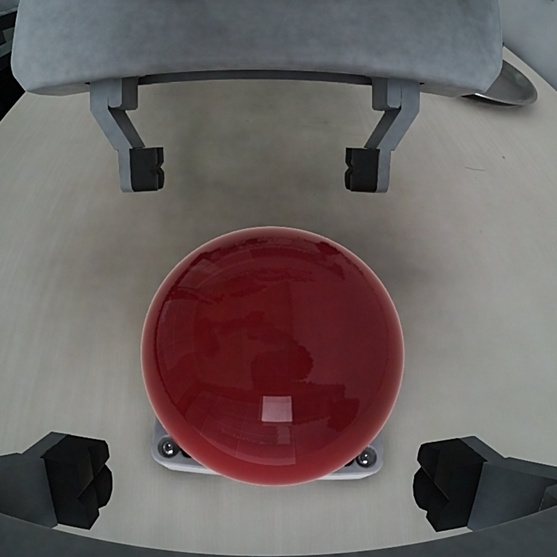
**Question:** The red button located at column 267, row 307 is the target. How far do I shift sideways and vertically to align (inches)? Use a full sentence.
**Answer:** The alignment correction needed for the red button located at column 267, row 307 in the gripper frame is 0.0 inches to the right and 1.6 inches up.

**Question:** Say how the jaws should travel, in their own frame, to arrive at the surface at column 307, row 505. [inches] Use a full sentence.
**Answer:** Reaching the surface at column 307, row 505 means the fingers travel 0.7 inches to the right, 1.6 inches down and 1.7 inches forward.

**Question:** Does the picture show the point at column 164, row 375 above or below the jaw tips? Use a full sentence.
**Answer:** In the picture, the point at column 164, row 375 is above the jaw tips.

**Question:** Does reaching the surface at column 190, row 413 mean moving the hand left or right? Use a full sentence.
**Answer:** The side of the gripper that the surface at column 190, row 413 is on is the left.

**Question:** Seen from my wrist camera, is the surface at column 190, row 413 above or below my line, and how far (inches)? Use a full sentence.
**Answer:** In the tool frame, the up-or-down offset from the tool line to the surface at column 190, row 413 is 0.5 inches up.

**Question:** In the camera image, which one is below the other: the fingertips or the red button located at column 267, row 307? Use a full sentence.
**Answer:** In the camera image, the fingertips are below the red button located at column 267, row 307.

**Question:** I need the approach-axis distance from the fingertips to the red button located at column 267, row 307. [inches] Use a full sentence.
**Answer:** Looking down the gripper's axis, the fingertips are behind the red button located at column 267, row 307 by 0.5 inches.

